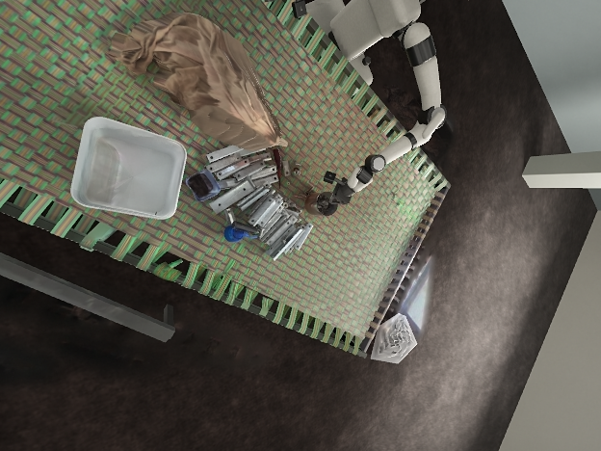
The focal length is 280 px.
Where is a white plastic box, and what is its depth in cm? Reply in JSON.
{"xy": [114, 157], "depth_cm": 90.4}
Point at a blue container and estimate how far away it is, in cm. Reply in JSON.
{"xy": [204, 183], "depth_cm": 106.1}
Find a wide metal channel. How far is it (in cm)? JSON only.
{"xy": [216, 205], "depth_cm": 109.9}
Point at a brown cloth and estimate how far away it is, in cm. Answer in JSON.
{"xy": [189, 47], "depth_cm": 95.6}
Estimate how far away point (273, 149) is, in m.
1.22
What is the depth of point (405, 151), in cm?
104.8
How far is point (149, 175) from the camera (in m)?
0.96
